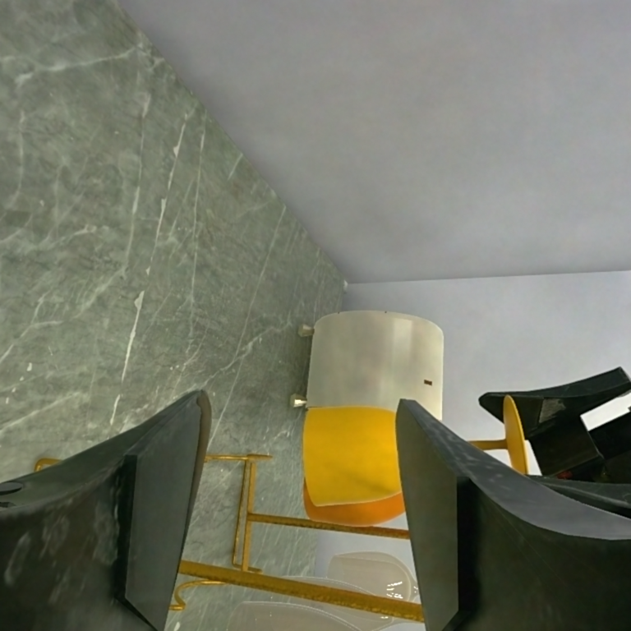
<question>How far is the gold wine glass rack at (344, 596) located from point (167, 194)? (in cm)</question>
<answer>That's roughly 44.9 centimetres.</answer>
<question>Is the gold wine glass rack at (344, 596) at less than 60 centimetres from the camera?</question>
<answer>yes</answer>
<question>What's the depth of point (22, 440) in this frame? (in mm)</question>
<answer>It's about 379 millimetres away.</answer>
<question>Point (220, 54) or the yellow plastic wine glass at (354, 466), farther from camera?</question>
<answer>point (220, 54)</answer>
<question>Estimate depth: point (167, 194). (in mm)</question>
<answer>The camera is 542 millimetres from point (167, 194).</answer>
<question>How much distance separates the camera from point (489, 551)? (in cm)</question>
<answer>Roughly 7.8 centimetres from the viewpoint.</answer>
